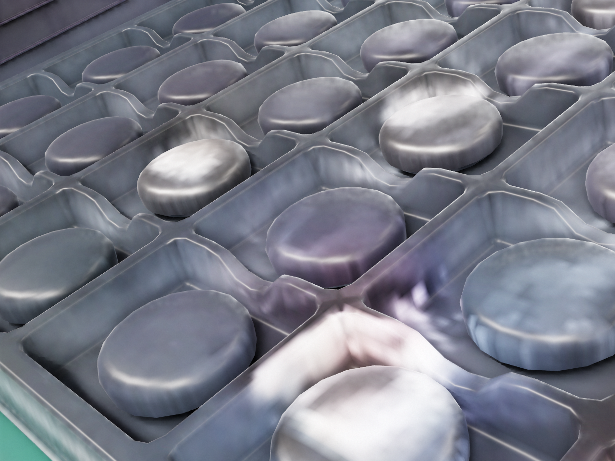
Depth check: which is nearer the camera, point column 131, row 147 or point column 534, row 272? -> point column 534, row 272
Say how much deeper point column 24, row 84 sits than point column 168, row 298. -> about 0.198 m
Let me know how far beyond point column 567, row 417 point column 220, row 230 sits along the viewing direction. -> about 0.101 m
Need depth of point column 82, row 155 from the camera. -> about 0.324 m
